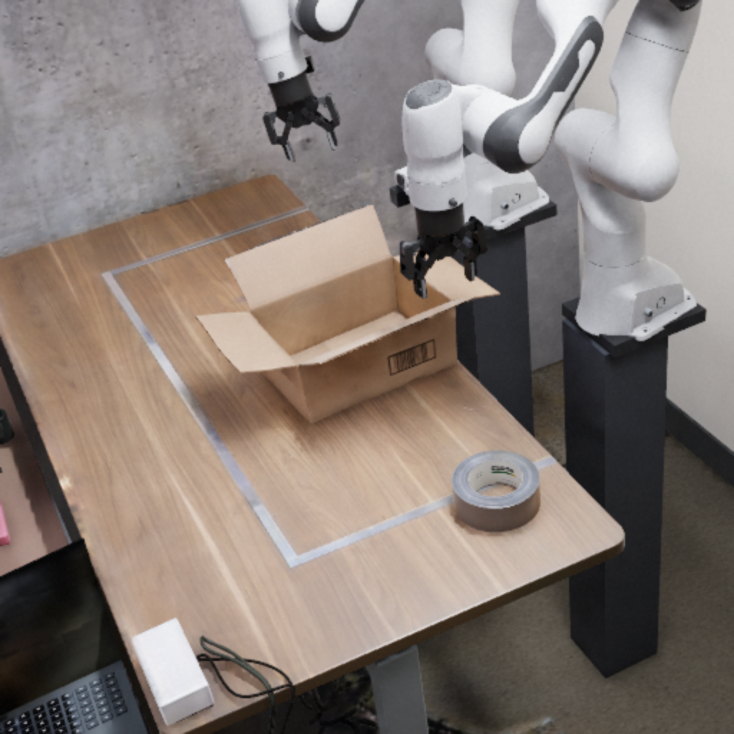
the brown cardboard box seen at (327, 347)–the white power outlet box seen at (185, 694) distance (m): 0.85
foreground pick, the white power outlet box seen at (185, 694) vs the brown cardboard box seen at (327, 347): white power outlet box
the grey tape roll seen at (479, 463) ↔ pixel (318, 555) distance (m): 0.29
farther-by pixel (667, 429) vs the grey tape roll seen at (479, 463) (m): 1.42
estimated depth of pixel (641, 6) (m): 1.97
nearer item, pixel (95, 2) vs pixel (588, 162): pixel (588, 162)
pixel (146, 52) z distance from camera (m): 2.70
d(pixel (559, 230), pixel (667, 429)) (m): 0.63
